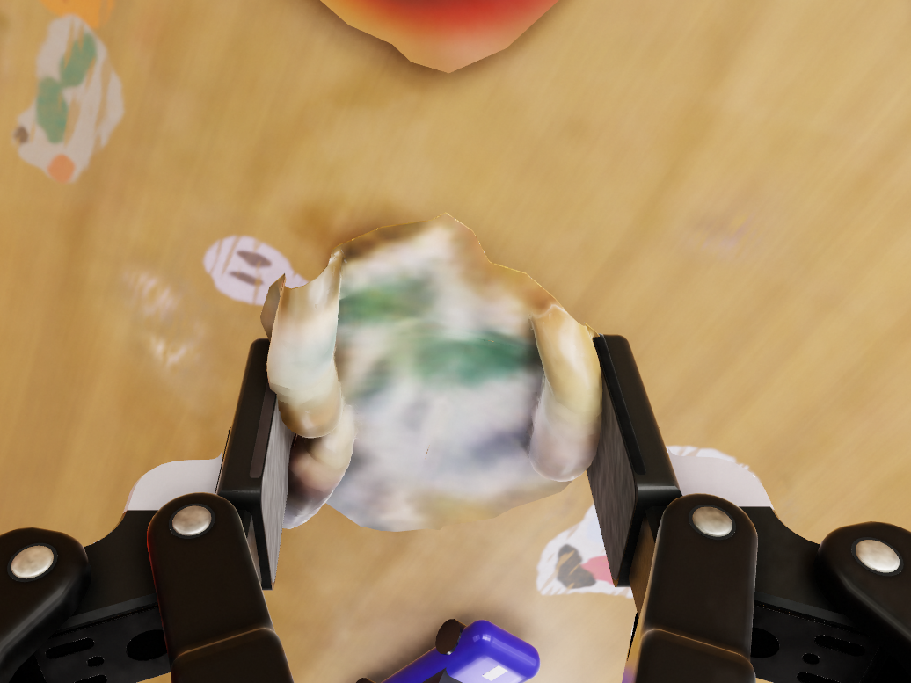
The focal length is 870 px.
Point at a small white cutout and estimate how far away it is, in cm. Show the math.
Pixel: (375, 341)
Endpoints: (270, 389), (596, 354)
Size in pixels = sqrt((596 - 270)**2 + (389 - 354)**2) = 328 px
True size ~ 5.1 cm
Distance from the camera = focal length * true size / size in pixels = 870 * 5.1 / 328 = 13.5 cm
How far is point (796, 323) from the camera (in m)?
0.19
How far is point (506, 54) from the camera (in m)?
0.15
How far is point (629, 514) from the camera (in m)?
0.12
